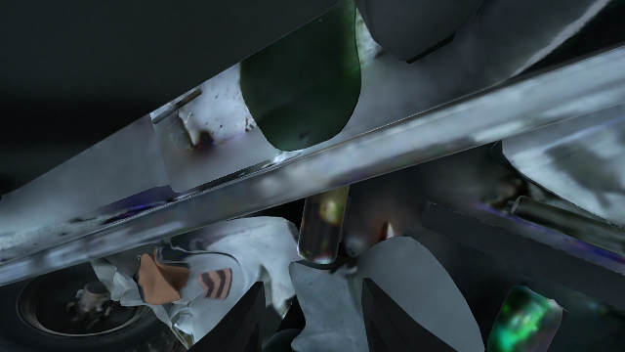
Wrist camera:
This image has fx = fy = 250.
**Looking down the gripper's axis, how far ahead of the tips is the thin metal rod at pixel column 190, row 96 (centimetres)?**
17.4

**How much should the claw move across and up or down to aim at the short dark cylinder (centimetres)? Count right and up as positive.**
(+0.4, +0.9)

**Would you say the thin metal rod is left or right of the gripper?**
left

**What's the depth to the short dark cylinder (centimetres)?**
13.3

**How far vertically does the thin metal rod sit from the gripper's forward line, in the gripper's own frame (centimetres)? Use signs: + is up.**
+6.9

**I'm the arm. In my wrist camera, how far is the spot at pixel column 231, row 53 above or below where I'm pointing (centimetres)? Positive means up.**
+9.3

